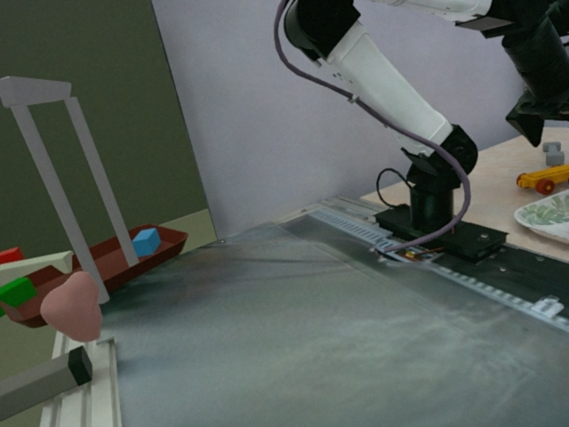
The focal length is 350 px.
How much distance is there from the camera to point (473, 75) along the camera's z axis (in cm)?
98.2

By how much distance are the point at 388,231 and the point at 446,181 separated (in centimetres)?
14.2

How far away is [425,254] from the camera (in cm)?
52.2

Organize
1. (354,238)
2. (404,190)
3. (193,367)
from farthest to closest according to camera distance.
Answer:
(404,190), (354,238), (193,367)

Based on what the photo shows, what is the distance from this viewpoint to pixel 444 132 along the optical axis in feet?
1.559

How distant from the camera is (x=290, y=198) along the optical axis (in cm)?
79.9

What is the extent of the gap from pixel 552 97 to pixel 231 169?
0.546 m

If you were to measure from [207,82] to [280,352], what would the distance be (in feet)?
1.647

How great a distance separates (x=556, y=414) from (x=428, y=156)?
31.7cm

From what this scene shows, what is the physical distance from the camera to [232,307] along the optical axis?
18.88 inches

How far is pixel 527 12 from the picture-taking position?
437mm

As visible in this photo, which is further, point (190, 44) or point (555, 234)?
point (190, 44)

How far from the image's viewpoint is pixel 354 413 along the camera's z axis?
0.981 ft

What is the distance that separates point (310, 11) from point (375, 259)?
1.111 ft

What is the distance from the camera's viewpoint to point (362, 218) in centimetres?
67.1

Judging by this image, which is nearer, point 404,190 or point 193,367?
point 193,367

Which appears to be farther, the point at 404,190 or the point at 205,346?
the point at 404,190

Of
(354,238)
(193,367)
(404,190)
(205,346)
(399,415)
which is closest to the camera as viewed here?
(399,415)

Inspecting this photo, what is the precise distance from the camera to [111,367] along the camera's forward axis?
0.433 metres

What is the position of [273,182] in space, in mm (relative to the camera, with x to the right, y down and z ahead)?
(-24, -67, 770)

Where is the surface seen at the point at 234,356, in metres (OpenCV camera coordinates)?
(-0.056, 0.158, 0.391)

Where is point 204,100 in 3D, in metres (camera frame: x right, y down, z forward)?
(-0.151, -0.213, 0.662)

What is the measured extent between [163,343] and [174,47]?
19.28 inches
